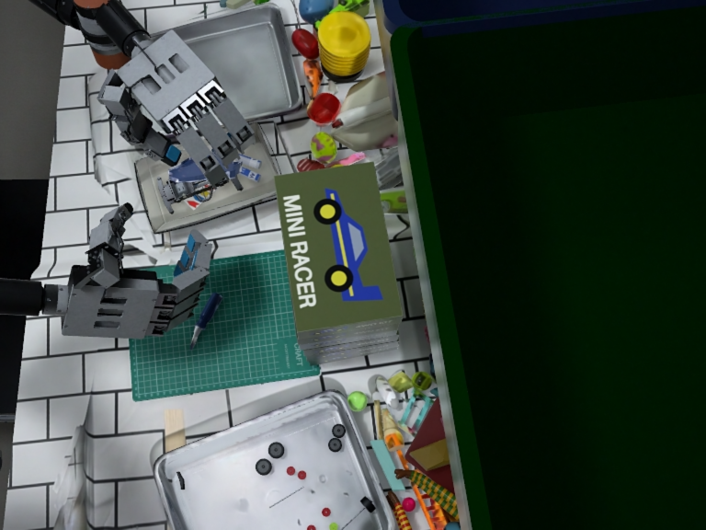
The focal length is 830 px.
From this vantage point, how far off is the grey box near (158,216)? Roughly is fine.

1.4 m.

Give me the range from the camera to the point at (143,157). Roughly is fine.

1.4 m.

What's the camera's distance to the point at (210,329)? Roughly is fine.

1.4 m.

